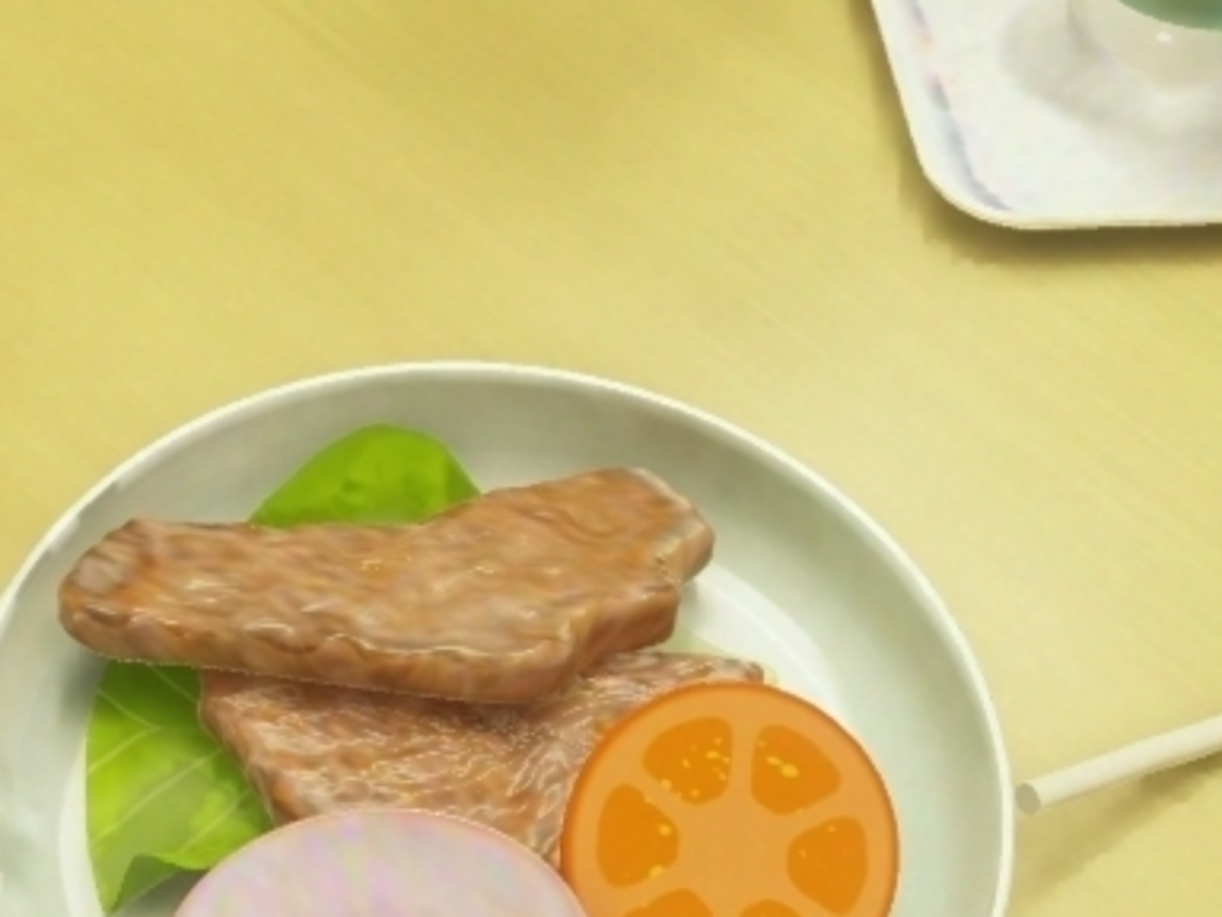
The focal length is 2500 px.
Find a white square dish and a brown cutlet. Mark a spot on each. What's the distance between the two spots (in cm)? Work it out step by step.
White square dish: pixel (1007, 151), depth ≈ 66.4 cm
Brown cutlet: pixel (577, 568), depth ≈ 52.8 cm
Difference in the image plane ≈ 15.8 cm
Depth difference = 66.4 - 52.8 = 13.6 cm
Distance = √(difference in the image plane² + depth difference²) = √(15.8² + 13.6²) = 20.8 cm
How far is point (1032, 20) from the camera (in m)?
0.70
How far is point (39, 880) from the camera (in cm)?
50.0
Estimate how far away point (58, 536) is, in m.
0.53
